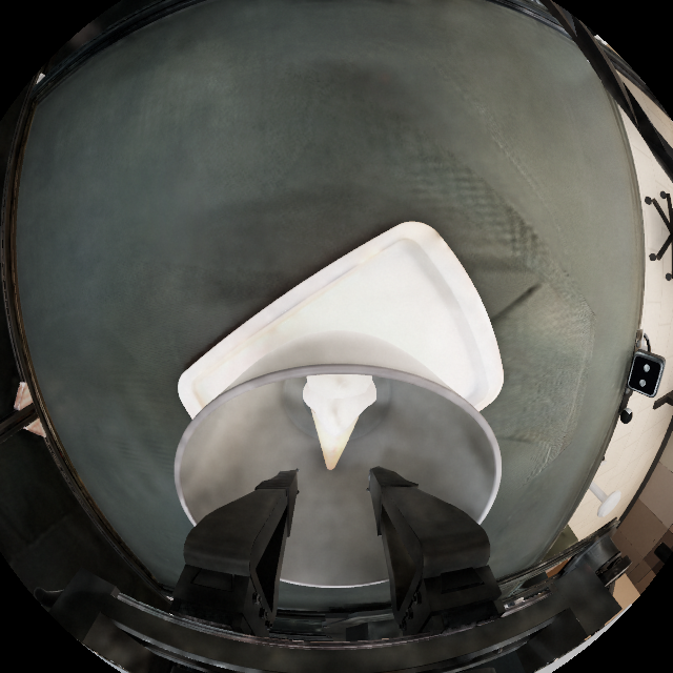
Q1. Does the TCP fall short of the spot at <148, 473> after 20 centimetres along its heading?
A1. No

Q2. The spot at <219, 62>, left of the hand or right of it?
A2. Left

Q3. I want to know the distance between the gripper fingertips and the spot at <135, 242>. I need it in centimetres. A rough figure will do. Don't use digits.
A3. Twenty-one centimetres

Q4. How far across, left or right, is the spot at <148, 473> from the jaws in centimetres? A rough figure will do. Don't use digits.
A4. Left: twenty centimetres

